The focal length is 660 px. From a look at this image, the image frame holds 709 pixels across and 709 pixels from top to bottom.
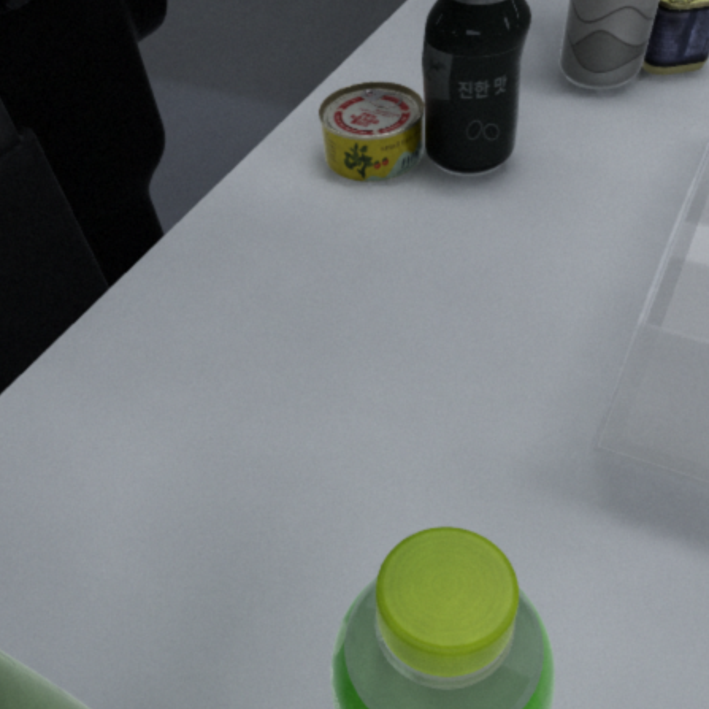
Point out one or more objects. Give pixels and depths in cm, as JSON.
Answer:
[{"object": "black bottle", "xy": [473, 68], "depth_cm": 46.9}, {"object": "food can", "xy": [383, 126], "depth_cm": 52.0}]

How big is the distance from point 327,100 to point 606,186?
21.2 centimetres

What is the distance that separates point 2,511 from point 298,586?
0.540 ft

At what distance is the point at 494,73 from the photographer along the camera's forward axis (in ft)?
1.551

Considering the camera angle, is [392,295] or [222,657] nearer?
[222,657]

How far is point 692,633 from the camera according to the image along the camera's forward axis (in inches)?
10.13

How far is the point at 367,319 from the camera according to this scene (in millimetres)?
420

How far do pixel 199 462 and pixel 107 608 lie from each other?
8.9 cm

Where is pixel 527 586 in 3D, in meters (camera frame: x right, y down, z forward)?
(0.079, 0.107, 0.280)

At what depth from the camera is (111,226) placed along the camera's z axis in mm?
792

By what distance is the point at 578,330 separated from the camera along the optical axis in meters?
0.398

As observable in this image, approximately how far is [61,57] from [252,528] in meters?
0.536

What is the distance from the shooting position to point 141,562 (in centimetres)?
30.7

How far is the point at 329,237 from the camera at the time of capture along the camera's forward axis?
0.483 metres

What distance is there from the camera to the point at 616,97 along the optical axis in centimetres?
58.5

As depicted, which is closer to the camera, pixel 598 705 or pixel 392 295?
pixel 598 705

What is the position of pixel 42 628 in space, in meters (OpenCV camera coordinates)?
(-0.145, 0.128, 0.285)

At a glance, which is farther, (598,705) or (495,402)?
(495,402)
